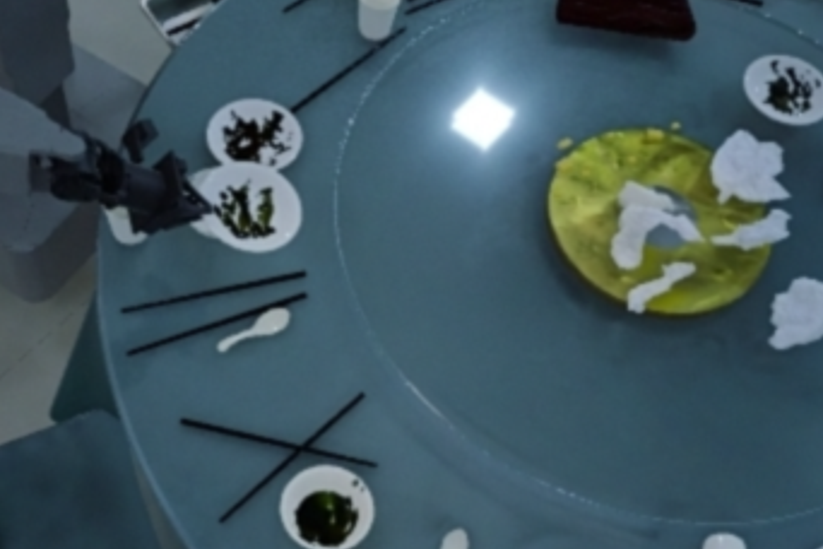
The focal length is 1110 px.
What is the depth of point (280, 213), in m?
1.54
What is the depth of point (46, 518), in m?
1.73
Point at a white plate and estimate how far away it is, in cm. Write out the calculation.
Position in the image: (249, 196)
Opposite edges: (212, 207), (300, 207)
Size in pixels = 300 - 212 = 88 px
Physical size: about 12.1 cm
Distance = focal length * physical size / size in pixels = 1110 * 12.1 / 88 = 152.6 cm
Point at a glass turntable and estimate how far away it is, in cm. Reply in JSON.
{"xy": [458, 316], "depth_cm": 155.2}
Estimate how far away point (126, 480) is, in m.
1.77
